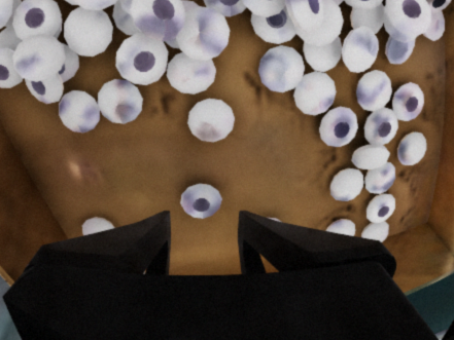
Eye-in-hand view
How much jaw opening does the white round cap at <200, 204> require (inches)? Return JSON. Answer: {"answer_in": 0.7}
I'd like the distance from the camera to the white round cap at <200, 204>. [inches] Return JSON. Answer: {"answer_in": 5.7}
